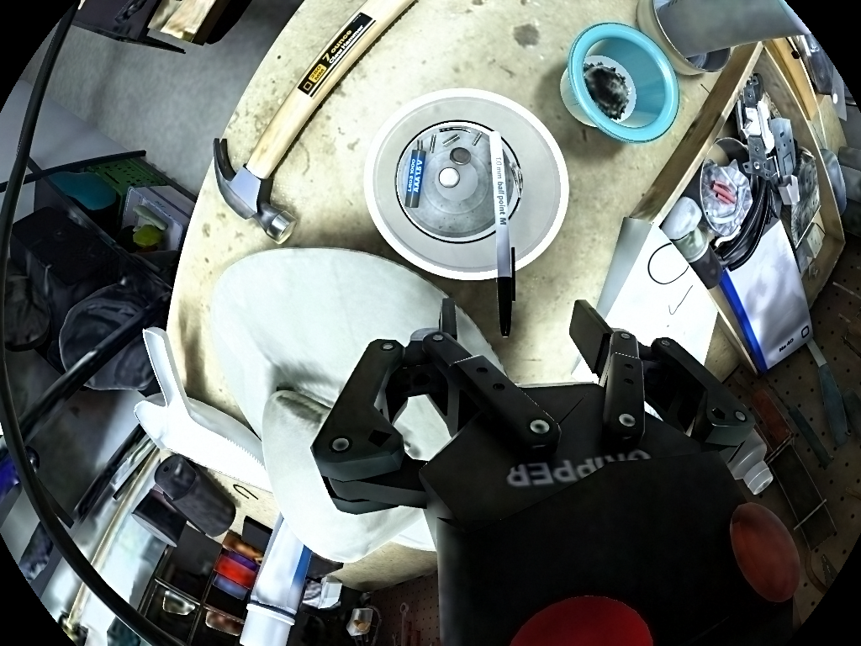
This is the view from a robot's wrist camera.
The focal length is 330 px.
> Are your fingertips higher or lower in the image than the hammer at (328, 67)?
lower
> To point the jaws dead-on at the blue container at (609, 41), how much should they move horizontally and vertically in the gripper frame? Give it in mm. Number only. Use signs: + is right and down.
[+67, -170]
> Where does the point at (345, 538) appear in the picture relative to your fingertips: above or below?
below
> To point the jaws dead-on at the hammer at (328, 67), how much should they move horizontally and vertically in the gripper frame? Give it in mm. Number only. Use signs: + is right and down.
[-119, -151]
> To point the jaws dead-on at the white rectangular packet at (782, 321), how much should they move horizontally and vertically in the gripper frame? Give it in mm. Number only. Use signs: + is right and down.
[+339, +24]
